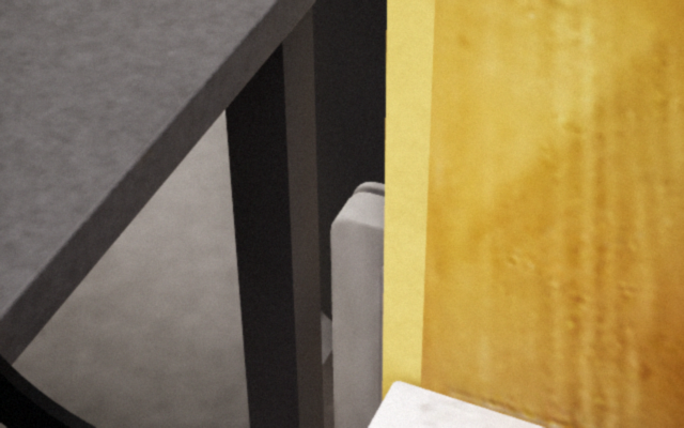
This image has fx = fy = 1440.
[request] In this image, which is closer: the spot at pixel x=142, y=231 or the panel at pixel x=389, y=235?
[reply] the panel at pixel x=389, y=235
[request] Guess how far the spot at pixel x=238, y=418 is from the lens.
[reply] 117.5 cm
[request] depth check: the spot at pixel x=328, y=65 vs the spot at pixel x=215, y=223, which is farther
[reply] the spot at pixel x=215, y=223
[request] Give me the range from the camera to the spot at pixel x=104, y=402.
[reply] 119.0 cm
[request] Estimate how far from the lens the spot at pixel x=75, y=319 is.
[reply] 126.4 cm
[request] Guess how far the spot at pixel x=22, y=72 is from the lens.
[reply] 67.3 cm
